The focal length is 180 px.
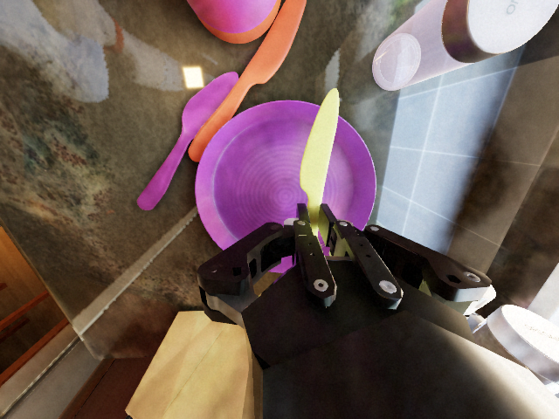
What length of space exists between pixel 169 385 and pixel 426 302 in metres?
0.257

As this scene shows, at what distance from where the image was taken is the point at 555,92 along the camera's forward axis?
17.9 centimetres

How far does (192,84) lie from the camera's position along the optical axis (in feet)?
0.559

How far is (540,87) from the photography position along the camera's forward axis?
177 mm

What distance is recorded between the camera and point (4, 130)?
0.598 feet

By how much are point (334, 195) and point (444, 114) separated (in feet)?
0.430

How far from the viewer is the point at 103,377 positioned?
29.9cm

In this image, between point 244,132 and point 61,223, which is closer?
point 244,132

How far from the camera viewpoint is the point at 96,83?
0.169 m

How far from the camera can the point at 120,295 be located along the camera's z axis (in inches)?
10.56

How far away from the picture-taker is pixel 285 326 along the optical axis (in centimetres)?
6.4

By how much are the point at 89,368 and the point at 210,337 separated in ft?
1.012

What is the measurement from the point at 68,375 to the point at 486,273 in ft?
2.324

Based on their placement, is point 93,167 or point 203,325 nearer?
point 93,167

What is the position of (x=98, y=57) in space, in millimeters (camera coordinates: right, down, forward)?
(-158, -133, 162)

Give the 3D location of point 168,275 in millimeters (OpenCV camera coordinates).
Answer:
(-154, 91, 256)

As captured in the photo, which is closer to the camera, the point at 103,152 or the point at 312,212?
the point at 312,212
